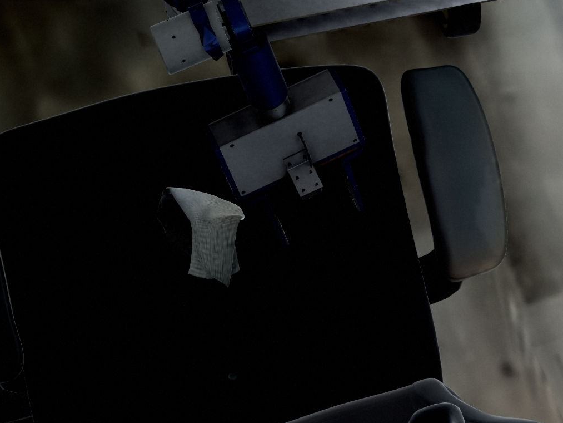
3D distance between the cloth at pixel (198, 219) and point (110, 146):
0.2m
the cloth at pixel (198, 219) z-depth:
2.6m
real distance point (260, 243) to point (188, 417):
0.2m
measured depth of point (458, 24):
3.1m
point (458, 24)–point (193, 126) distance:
0.5m
